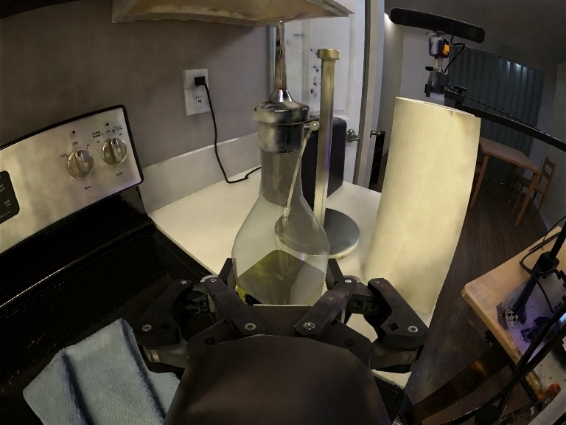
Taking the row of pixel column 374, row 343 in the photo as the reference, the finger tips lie above it.
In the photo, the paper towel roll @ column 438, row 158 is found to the right of the gripper.
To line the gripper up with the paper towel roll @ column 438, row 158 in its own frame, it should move 170 mm to the right and 97 mm up.
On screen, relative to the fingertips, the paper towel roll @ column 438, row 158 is higher.
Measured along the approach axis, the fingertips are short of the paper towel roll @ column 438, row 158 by 48 mm.
